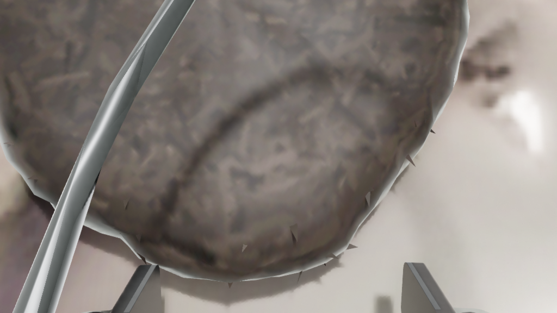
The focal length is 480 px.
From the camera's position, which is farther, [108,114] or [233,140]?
[233,140]

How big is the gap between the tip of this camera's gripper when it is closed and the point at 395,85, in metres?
0.084

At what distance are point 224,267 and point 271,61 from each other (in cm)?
7.7

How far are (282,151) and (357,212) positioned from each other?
37 millimetres

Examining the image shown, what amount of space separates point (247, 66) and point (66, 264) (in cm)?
10.9

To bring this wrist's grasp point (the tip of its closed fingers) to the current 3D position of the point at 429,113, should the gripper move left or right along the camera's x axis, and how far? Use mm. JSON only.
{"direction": "right", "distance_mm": 58}

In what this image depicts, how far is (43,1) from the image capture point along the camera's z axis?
18.4 cm

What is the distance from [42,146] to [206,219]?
6.4cm

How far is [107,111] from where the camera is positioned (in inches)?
3.84

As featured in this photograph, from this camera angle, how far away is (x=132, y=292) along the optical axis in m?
0.148

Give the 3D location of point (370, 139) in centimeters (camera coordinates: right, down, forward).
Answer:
(3.5, -0.6, 18.2)

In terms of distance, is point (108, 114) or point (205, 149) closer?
point (108, 114)

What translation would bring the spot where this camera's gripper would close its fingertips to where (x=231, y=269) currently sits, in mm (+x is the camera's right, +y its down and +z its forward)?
(-18, -4, -16)

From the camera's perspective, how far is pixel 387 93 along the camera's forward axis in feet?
0.606

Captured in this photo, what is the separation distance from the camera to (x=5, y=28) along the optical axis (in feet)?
0.600

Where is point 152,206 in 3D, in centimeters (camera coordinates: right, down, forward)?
(-4.5, 1.8, 16.9)

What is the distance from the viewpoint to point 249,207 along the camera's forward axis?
170 mm

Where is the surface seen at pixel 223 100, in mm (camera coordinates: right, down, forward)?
(-20, -20, 176)

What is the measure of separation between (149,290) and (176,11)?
0.095 meters

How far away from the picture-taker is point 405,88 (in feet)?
0.612

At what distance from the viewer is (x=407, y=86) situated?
187mm

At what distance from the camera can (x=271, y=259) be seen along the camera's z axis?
0.558 feet
